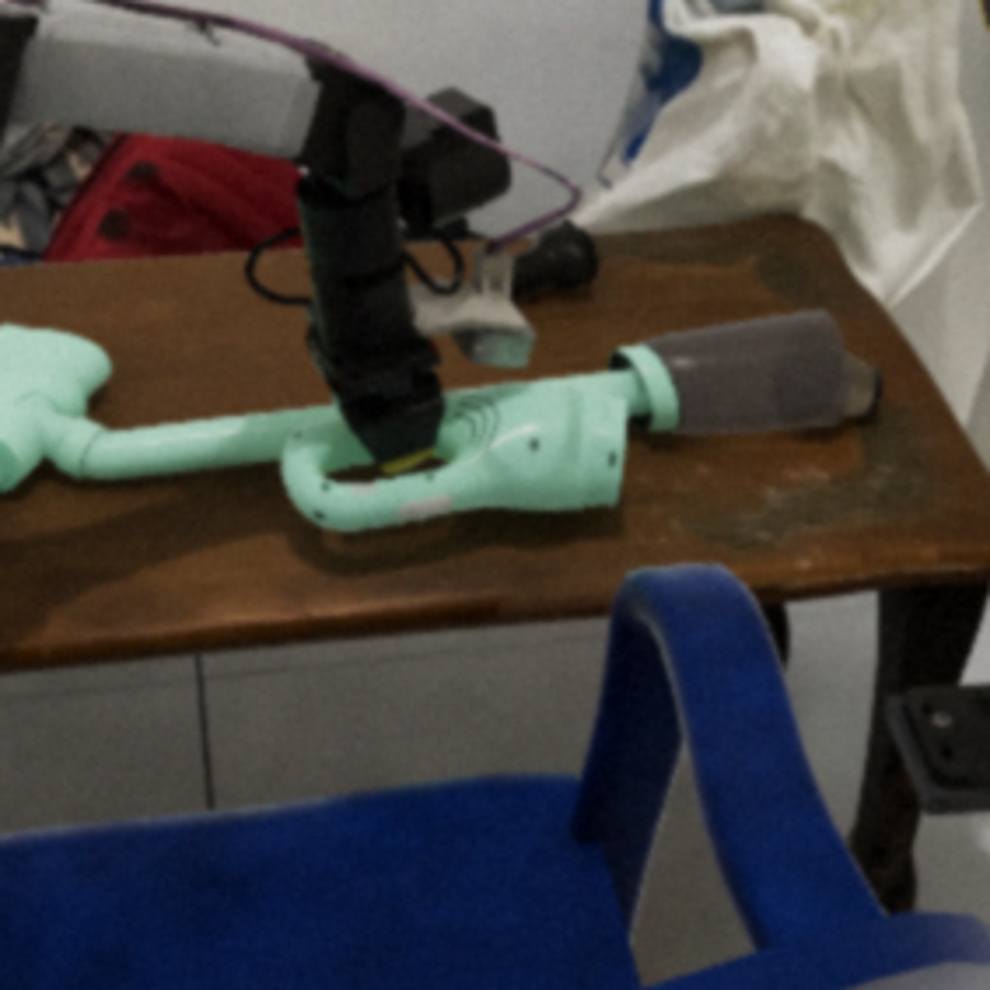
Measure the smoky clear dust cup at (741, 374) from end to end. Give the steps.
Physical size ≈ 14.2 cm
Edges: (644, 384), (849, 365)
Apparent size = √((849 − 644)² + (384 − 365)²) = 206 px
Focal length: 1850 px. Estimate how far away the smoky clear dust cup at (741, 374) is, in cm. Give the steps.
Distance = focal length × physical size / apparent size = 1850 × 14.2 / 206 = 127.5 cm
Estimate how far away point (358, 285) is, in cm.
108.4
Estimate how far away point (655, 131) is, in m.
1.689
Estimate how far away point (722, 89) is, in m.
1.564
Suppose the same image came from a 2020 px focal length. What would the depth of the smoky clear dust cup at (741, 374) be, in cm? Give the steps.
Distance = focal length × physical size / apparent size = 2020 × 14.2 / 206 = 139.2 cm
